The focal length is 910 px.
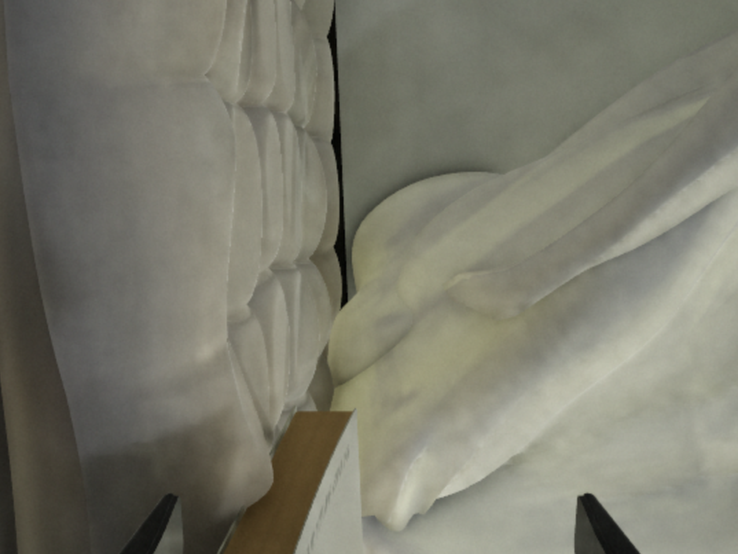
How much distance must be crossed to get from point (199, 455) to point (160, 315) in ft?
0.122

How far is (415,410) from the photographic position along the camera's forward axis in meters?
0.452

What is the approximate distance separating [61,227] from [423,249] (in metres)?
0.340

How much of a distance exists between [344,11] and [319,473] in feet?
1.430

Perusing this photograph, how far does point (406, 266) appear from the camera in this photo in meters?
0.542

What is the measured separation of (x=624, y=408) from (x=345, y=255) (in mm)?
253

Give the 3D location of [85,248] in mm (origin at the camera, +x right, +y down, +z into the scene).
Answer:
(-66, -7, 211)

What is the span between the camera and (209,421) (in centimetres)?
22.8

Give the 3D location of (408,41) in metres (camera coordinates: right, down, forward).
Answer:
(0.028, -0.164, 0.632)

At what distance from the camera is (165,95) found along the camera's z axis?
228 mm

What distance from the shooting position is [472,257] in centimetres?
49.8

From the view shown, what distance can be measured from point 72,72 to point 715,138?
29.3 cm

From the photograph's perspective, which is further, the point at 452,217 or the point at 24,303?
the point at 452,217

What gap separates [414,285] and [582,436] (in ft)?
0.417

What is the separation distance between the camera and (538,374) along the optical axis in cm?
42.2

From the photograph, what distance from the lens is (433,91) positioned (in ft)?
2.091

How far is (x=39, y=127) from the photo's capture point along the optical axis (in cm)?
20.8

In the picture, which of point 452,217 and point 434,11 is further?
point 434,11

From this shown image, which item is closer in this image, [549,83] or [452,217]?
[452,217]

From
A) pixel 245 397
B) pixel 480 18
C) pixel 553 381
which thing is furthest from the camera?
pixel 480 18

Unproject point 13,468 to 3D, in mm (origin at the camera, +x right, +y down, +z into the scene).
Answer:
(-91, 49, 234)

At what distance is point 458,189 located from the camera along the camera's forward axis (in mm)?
610

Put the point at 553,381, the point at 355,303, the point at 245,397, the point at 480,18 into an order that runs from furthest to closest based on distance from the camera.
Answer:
the point at 480,18
the point at 355,303
the point at 553,381
the point at 245,397
